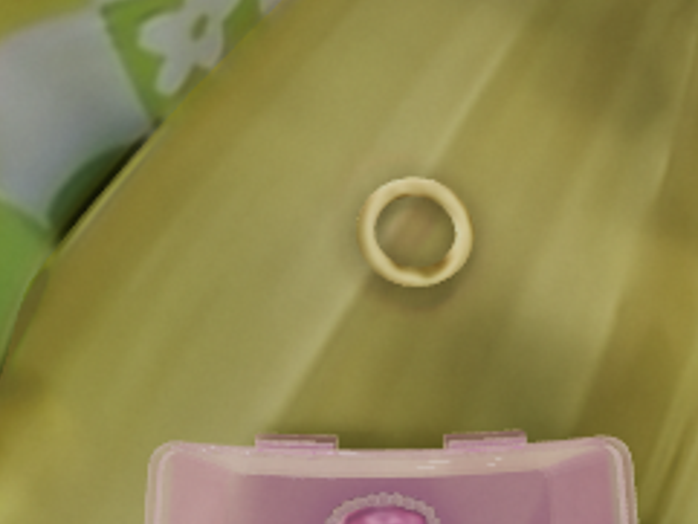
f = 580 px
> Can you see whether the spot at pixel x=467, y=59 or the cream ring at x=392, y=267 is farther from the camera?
Looks like the spot at pixel x=467, y=59.
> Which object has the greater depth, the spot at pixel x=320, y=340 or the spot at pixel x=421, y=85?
The spot at pixel x=421, y=85 is farther.
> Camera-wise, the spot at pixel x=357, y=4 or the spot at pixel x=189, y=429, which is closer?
The spot at pixel x=189, y=429 is in front.
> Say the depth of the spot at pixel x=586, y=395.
It's about 16.9 cm away.
